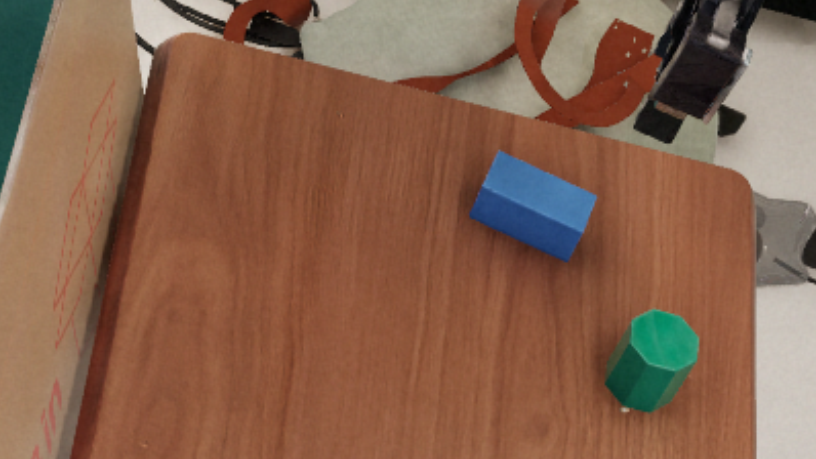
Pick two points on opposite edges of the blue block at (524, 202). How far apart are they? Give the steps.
Actual size ≈ 5.9 cm
Edges: (484, 184), (584, 230)
Apparent size = sqrt((584 - 484)^2 + (230 - 184)^2) = 110 px
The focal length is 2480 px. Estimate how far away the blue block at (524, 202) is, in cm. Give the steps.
Distance from the camera = focal length * actual size / apparent size = 2480 * 5.9 / 110 = 133.0 cm
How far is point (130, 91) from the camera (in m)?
1.316
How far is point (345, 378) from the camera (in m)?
1.257
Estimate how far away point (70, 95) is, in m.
1.167
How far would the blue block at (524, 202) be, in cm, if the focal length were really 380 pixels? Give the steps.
Distance from the camera = focal length * actual size / apparent size = 380 * 5.9 / 110 = 20.4 cm
